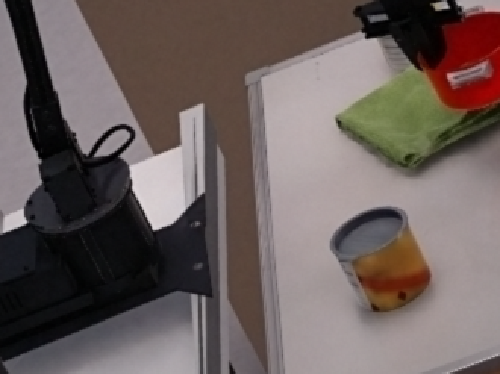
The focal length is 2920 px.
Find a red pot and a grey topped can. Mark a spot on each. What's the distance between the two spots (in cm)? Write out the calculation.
Red pot: at (475, 79), depth ≈ 243.2 cm
Grey topped can: at (400, 270), depth ≈ 235.3 cm
Offset in the image plane ≈ 17.0 cm
Depth offset = 243.2 − 235.3 = 7.9 cm
Total distance = √(offset in the image plane² + depth offset²) = √(17.0² + 7.9²) = 18.7 cm
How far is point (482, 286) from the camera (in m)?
2.340
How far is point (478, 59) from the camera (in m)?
2.523
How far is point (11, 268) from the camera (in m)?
2.532
